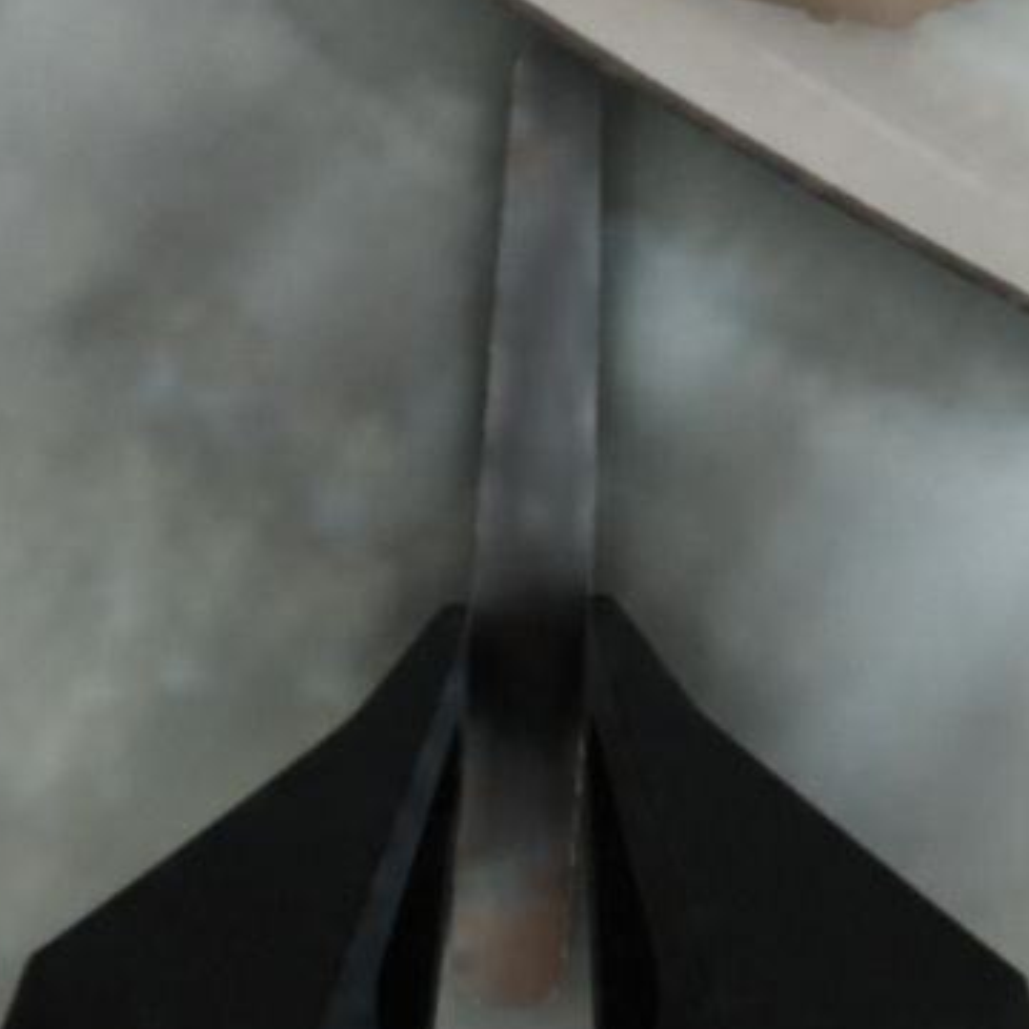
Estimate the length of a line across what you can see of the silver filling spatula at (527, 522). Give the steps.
Actual size ~ 1.5 cm
Endpoints: (477, 520), (594, 527)
Size in pixels = sqrt((594 - 477)**2 + (527 - 520)**2) = 117 px
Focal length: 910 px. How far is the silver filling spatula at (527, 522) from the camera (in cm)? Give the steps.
Distance = focal length * actual size / size in pixels = 910 * 1.5 / 117 = 11.7 cm
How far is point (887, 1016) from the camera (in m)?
0.04
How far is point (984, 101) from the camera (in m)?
0.10
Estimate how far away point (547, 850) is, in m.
0.12
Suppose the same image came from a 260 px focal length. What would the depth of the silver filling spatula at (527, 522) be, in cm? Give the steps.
Distance = focal length * actual size / size in pixels = 260 * 1.5 / 117 = 3.3 cm
